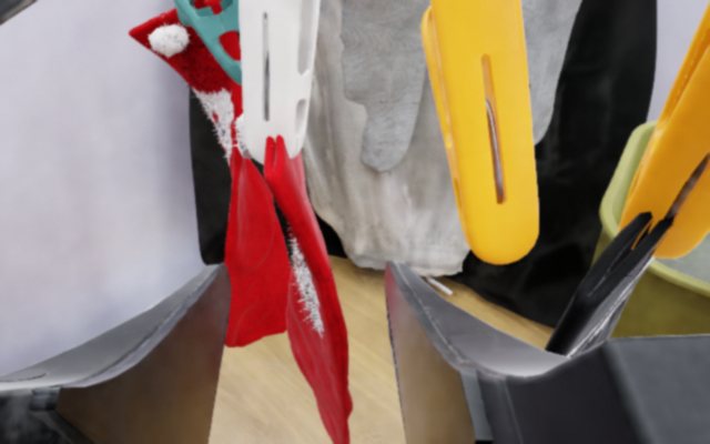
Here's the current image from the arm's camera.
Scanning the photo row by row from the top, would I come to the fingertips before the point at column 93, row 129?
No.
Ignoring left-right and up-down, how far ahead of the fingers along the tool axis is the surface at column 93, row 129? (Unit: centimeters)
Something like 29.7 cm.
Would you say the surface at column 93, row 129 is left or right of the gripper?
Easy: left.
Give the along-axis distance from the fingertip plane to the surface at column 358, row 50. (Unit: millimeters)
I'd say 319 mm.
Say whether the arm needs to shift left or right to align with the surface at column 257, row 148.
Left.
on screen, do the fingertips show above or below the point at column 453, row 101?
The fingertips appear below the point at column 453, row 101 in the image.
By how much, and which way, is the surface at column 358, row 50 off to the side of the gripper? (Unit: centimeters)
3.3 cm to the right or so.
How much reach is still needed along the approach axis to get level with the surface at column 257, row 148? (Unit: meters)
The surface at column 257, row 148 is 0.023 m ahead.
